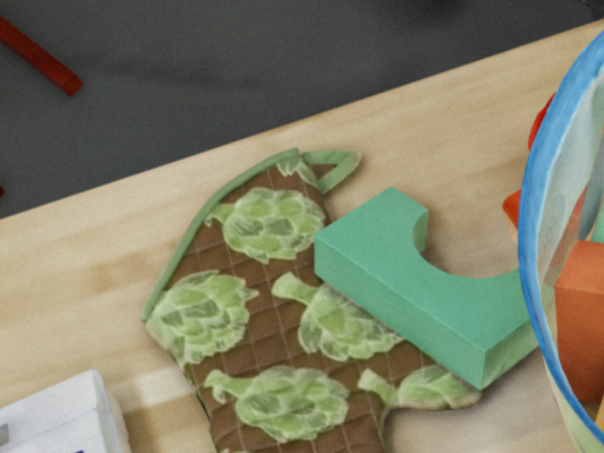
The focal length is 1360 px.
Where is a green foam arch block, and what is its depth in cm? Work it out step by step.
Position in the image: (462, 342)
Edge pixels: (339, 218), (531, 351)
Span in pixels = sqrt((531 - 339)**2 + (351 - 218)**2) = 234 px
Physical span ~ 15.7 cm
Distance from the camera = focal length * physical span / span in pixels = 1360 * 15.7 / 234 = 91.2 cm
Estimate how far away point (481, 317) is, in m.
0.843
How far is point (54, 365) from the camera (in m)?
0.967
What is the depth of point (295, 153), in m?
0.974
